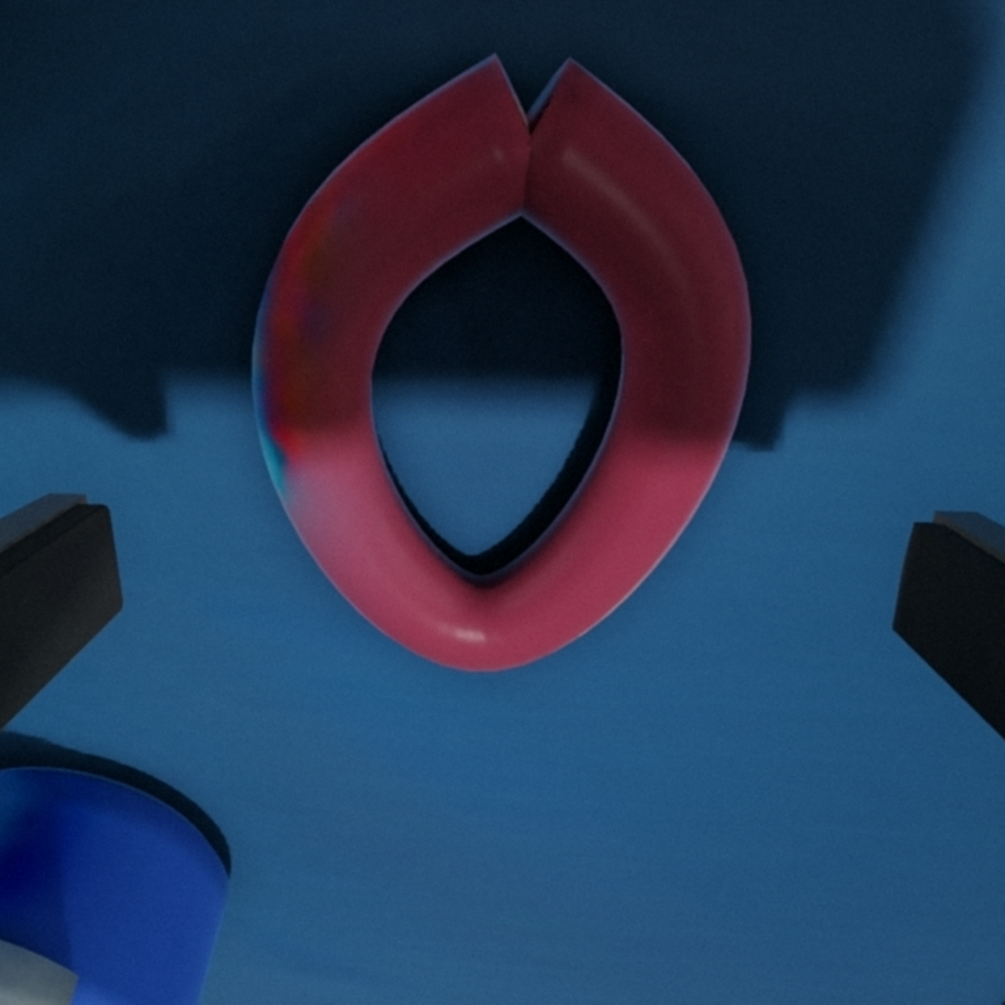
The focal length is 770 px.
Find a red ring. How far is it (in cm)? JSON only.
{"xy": [678, 309], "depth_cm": 8.8}
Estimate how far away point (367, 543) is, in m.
0.110
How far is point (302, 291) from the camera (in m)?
0.089
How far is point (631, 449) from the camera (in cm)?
10.1
